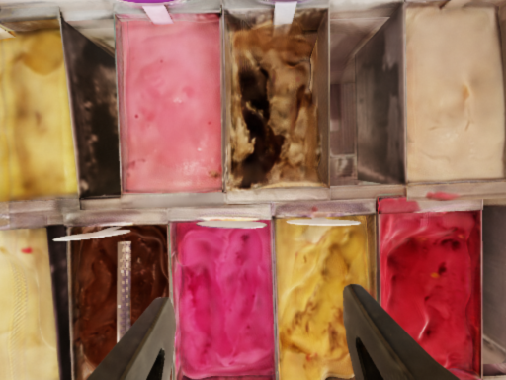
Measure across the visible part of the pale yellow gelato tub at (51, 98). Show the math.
Physical size ≈ 22.8 cm
Edges: (25, 8), (34, 215)
Size in pixels = √((34 − 25)² + (215 − 8)²) = 207 px
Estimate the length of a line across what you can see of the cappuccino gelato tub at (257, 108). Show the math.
Physical size ≈ 12.4 cm
Edges: (224, 94), (329, 94)
Size in pixels = 329 − 224 = 105 px
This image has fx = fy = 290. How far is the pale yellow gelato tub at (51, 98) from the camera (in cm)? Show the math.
Depth = focal length × physical size ÷ size in pixels = 290 × 22.8 ÷ 207 = 31.9 cm
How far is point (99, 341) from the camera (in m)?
0.366
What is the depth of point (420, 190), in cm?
32.2
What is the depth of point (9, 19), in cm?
31.5
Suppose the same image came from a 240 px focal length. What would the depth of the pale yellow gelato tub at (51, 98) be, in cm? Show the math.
Depth = focal length × physical size ÷ size in pixels = 240 × 22.8 ÷ 207 = 26.4 cm
